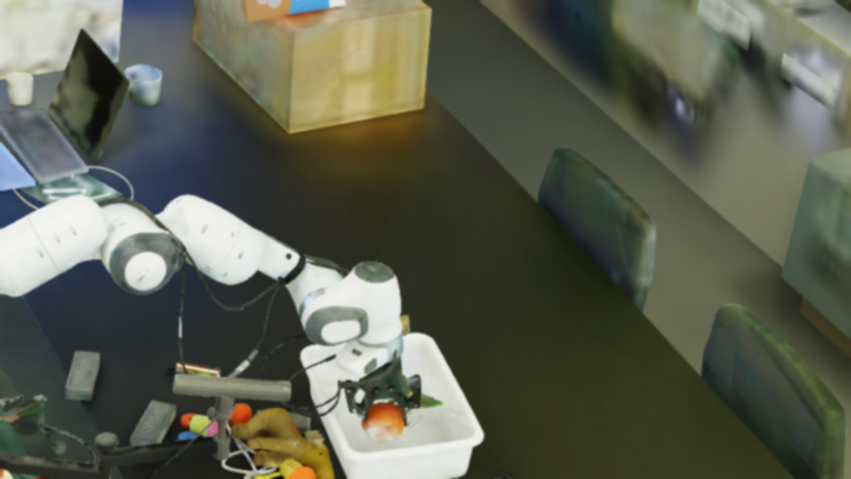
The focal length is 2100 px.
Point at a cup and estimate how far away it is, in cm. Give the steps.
Pixel: (18, 92)
Opposite edges: (19, 72), (19, 105)
Apparent size = 105 - 72 = 33 px
Real size ≈ 8.2 cm
Depth = focal length × real size / apparent size = 2100 × 8.2 / 33 = 521.8 cm
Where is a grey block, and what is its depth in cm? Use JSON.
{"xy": [147, 429], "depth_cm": 392.8}
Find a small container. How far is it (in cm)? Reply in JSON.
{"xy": [149, 87], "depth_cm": 500.8}
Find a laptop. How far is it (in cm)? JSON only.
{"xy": [92, 111], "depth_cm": 481.3}
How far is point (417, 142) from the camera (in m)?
5.00
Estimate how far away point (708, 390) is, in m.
4.24
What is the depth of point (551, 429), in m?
4.08
